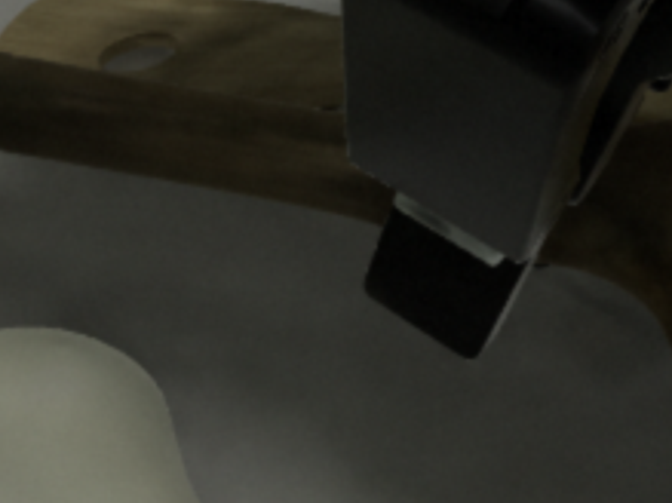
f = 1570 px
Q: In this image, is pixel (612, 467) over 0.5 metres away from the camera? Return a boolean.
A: false
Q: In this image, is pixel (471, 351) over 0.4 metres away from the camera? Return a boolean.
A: false
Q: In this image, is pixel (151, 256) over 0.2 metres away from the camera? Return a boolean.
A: true
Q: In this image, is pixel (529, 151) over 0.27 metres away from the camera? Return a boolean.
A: false
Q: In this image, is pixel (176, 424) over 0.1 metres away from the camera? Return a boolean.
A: true
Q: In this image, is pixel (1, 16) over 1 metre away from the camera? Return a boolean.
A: false
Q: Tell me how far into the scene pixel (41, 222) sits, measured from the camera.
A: 0.337 metres
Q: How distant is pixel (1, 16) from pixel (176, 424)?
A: 0.197 metres
